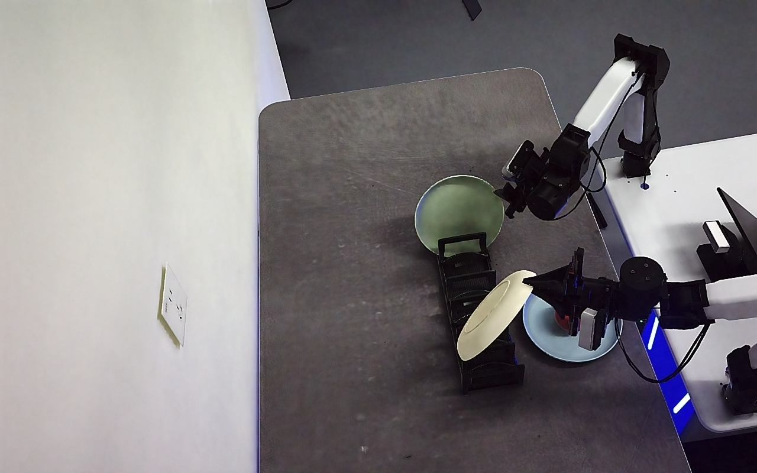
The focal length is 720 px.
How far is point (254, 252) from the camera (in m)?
1.621
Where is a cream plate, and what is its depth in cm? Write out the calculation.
Position in the image: (486, 314)
Edge pixels: (459, 355), (530, 271)
Span in pixels = √((530 − 459)² + (355 − 271)²) = 110 px
True span ≈ 18.8 cm
Distance = focal length × true span ÷ span in pixels = 720 × 18.8 ÷ 110 = 123.1 cm
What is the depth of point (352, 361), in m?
1.458
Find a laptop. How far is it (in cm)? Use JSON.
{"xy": [737, 213], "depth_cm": 143.3}
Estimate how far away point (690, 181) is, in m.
1.650
